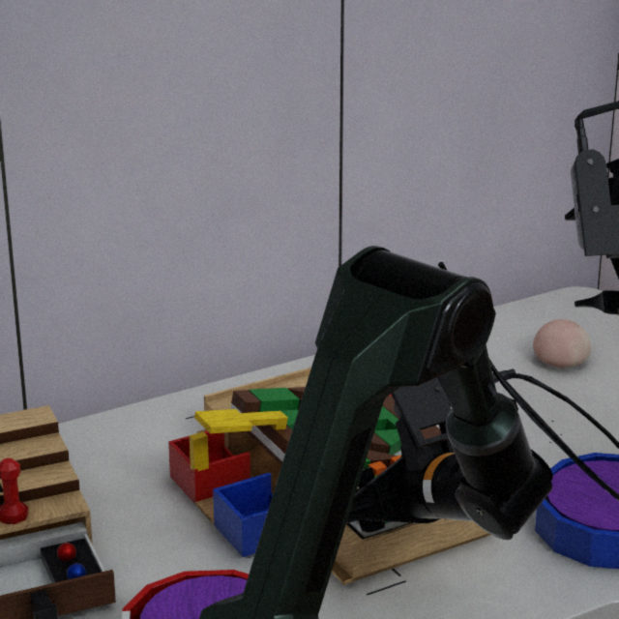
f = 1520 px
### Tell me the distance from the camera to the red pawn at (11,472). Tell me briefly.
The camera is 1.41 m from the red pawn at (11,472).

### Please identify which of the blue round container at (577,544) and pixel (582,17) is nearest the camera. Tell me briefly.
Pretty sure it's the blue round container at (577,544).

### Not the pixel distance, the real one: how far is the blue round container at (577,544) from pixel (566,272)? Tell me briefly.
That's roughly 0.66 m.

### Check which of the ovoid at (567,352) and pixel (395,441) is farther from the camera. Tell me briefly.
The ovoid at (567,352) is further.

